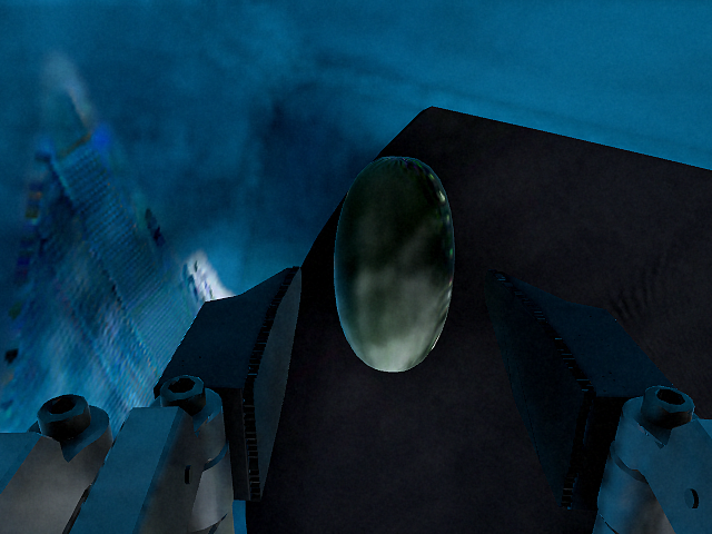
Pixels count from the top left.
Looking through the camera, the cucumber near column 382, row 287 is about 12.6 cm away.
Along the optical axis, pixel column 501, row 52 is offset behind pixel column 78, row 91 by 2.9 cm.
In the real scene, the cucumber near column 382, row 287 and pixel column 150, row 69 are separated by 6.5 cm, point to point.
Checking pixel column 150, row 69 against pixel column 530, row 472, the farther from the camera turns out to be pixel column 530, row 472.
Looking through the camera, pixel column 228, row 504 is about 7.2 cm away.
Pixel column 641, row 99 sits 12.2 cm from the camera.
